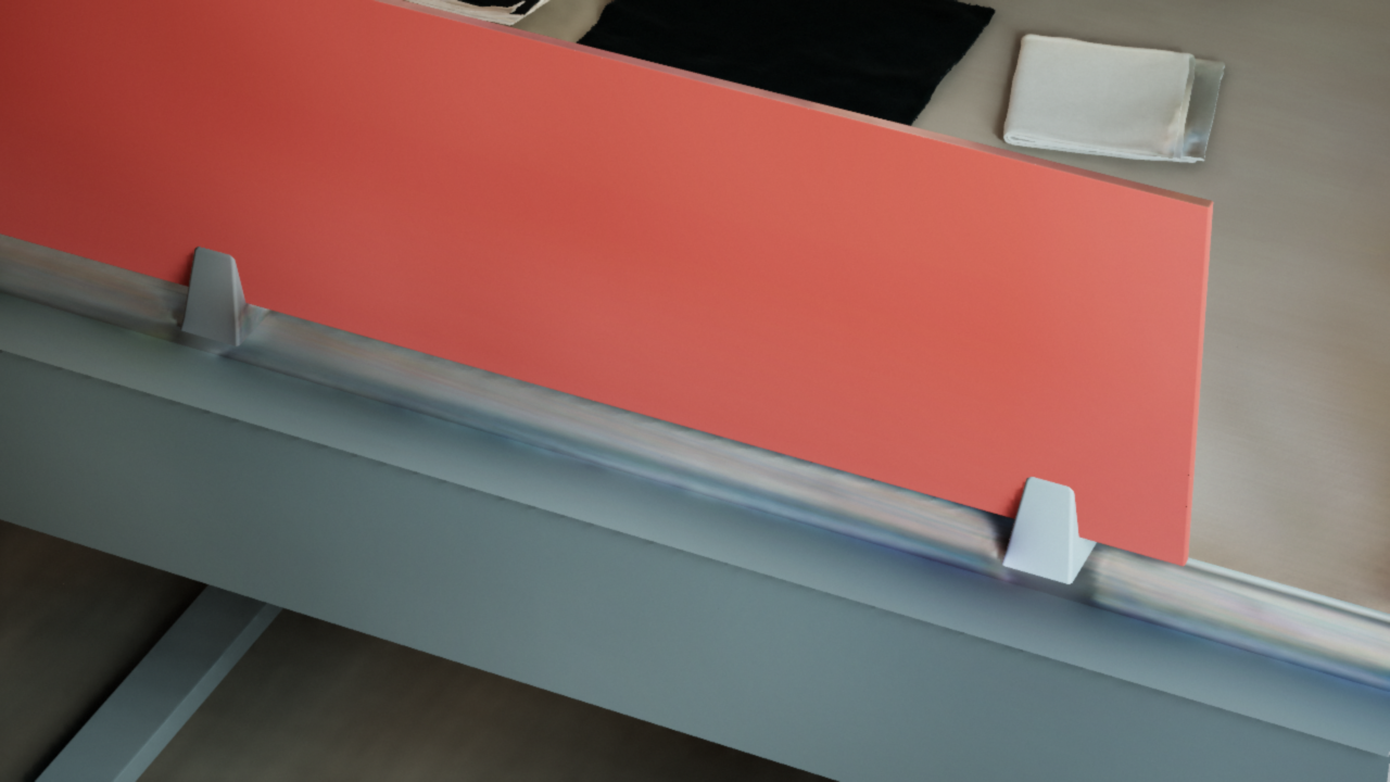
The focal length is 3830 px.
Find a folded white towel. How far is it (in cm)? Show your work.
Pixel: (1125, 95)
Edges: (1012, 87), (1213, 113)
Size in pixels = √((1213 - 1012)² + (113 - 87)²) = 203 px
Physical size ≈ 17.0 cm
Depth = focal length × physical size / size in pixels = 3830 × 17.0 / 203 = 320.7 cm
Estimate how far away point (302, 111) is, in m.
2.75
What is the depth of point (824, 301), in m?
2.64
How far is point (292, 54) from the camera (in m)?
2.73
